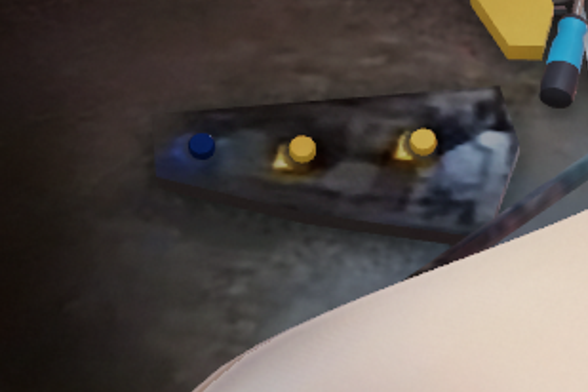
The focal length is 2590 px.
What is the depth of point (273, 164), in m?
1.427
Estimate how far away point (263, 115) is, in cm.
144.3
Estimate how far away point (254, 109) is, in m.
1.444
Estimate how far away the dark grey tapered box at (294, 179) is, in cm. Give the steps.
Physical size ≈ 19.3 cm
Edges: (167, 190), (515, 162)
Size in the image = √((515 - 167)² + (190 - 162)²) = 349 px
Depth = focal length · physical size / size in the image = 2590 · 19.3 / 349 = 143.2 cm
